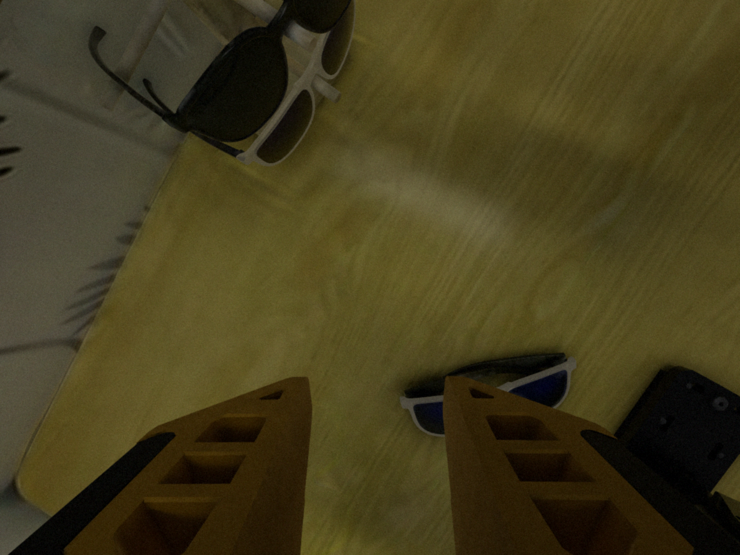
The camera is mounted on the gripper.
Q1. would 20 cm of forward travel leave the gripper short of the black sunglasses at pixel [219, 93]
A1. No.

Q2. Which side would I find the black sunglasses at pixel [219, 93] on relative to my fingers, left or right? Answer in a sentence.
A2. Relative to my fingers, the black sunglasses at pixel [219, 93] is on my left.

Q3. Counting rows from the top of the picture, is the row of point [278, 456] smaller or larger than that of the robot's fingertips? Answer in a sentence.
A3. The row number is larger for point [278, 456].

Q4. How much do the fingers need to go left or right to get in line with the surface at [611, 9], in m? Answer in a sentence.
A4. With respect to the gripper tips, the lateral displacement of the surface at [611, 9] is 0.180 m to the right.

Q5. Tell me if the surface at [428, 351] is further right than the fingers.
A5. Yes.

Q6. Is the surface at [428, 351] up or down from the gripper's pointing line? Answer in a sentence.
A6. For pointing at the surface at [428, 351], the required vertical shift in the gripper's frame is down.

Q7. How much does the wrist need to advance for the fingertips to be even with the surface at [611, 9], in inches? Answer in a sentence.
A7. The forward distance from the fingertips along the gripper's axis to the surface at [611, 9] is 11.3 in.

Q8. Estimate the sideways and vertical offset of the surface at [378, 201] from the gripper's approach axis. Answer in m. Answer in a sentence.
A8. The sideways and vertical offset from the gripper's axis to the surface at [378, 201] is 0.001 m to the right and 0.029 m down.

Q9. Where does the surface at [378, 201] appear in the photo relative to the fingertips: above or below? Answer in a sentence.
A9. In the photo, the surface at [378, 201] is above the fingertips.

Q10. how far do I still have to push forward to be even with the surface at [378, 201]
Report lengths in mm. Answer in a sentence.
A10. Along the gripper's pointing direction, the surface at [378, 201] lies ahead of the fingertips by 240 mm.

